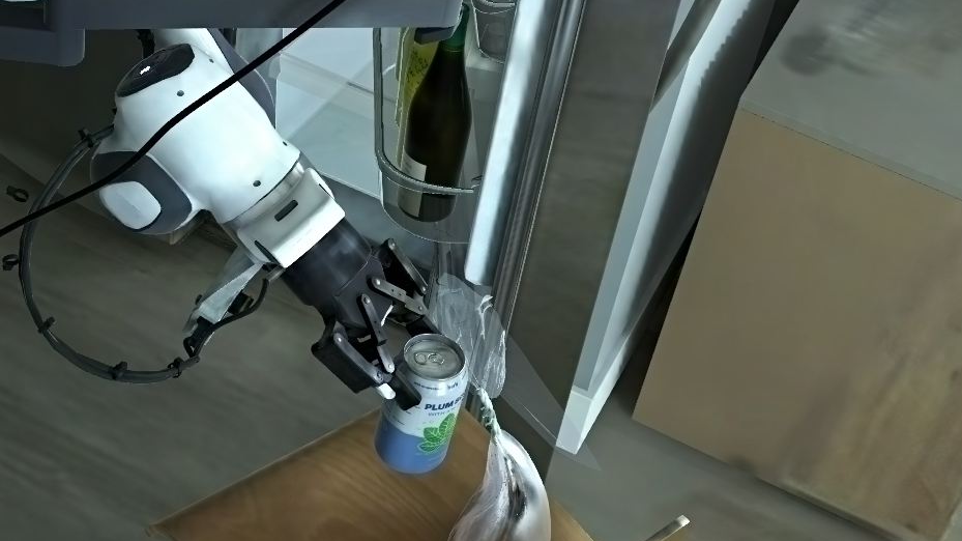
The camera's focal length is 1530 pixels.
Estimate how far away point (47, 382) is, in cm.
234.5
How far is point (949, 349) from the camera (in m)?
2.17
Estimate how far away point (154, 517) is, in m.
2.19
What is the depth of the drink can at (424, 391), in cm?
136.8
